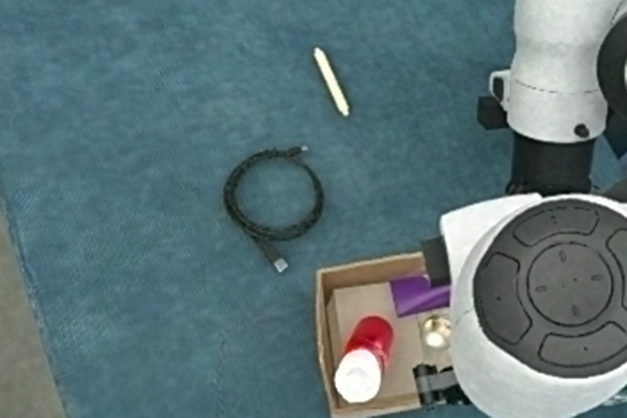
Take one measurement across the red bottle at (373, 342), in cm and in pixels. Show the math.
Physical size ≈ 4.1 cm
Edge pixels: (352, 332), (391, 351)
Apparent size = √((391 - 352)² + (351 - 332)²) = 43 px
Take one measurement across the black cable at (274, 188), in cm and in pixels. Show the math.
Physical size ≈ 11.2 cm
Edge pixels: (247, 158), (310, 229)
Apparent size = √((310 - 247)² + (229 - 158)²) = 95 px
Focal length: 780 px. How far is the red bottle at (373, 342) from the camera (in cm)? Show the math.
Distance from the camera = focal length × physical size / apparent size = 780 × 4.1 / 43 = 74.4 cm
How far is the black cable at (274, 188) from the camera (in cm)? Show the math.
Distance from the camera = focal length × physical size / apparent size = 780 × 11.2 / 95 = 92.0 cm
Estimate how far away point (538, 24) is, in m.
0.639
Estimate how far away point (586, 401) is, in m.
0.311
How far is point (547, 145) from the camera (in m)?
0.686
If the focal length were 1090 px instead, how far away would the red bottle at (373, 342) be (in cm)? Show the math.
Distance from the camera = focal length × physical size / apparent size = 1090 × 4.1 / 43 = 103.9 cm
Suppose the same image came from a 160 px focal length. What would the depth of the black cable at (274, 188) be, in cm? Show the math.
Distance from the camera = focal length × physical size / apparent size = 160 × 11.2 / 95 = 18.9 cm
